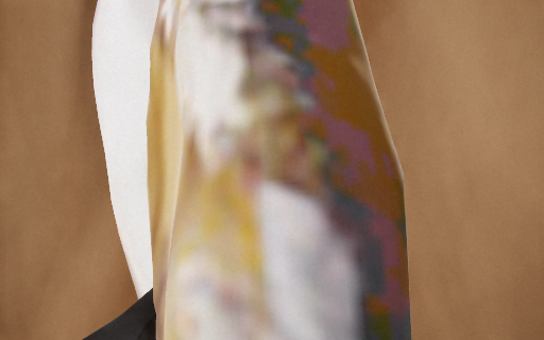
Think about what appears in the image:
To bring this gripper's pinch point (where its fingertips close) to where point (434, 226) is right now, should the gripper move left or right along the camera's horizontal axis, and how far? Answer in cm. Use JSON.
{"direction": "right", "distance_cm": 5.4}

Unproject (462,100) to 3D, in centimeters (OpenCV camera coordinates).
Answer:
(4.9, -1.8, 9.6)

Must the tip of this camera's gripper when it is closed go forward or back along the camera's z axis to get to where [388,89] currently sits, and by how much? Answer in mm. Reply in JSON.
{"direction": "forward", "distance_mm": 40}

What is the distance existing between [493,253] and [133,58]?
12.0 centimetres

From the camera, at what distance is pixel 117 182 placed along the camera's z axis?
0.401 feet

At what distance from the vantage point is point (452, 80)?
0.101 meters

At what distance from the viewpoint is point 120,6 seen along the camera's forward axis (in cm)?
12.9

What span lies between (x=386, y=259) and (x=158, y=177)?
5.4 centimetres

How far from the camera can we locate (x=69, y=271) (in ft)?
0.412

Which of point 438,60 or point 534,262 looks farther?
point 438,60

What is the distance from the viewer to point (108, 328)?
7.0 centimetres

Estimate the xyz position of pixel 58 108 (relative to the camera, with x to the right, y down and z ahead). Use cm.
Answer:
(-6.6, -1.9, 11.5)

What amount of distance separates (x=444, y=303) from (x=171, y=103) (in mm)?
93

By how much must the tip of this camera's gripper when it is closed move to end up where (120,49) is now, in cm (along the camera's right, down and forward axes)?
(-4.5, -7.4, 1.3)

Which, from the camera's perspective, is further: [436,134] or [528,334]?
[436,134]

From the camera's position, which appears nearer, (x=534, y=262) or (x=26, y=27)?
(x=534, y=262)

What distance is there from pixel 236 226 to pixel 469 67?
7.3cm

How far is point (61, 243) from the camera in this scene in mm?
120

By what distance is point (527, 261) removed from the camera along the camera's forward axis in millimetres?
73

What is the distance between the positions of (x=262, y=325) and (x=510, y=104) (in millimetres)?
67

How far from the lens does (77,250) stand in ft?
0.427

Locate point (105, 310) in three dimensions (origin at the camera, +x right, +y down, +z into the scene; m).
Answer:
(-0.070, 0.059, 0.156)

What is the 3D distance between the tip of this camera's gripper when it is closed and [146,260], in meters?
0.036

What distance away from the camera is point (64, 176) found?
0.120 meters

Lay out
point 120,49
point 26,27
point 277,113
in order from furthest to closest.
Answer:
point 120,49 → point 26,27 → point 277,113

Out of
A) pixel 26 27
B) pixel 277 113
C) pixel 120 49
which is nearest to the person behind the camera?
pixel 277 113

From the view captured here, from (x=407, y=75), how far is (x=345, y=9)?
58 millimetres
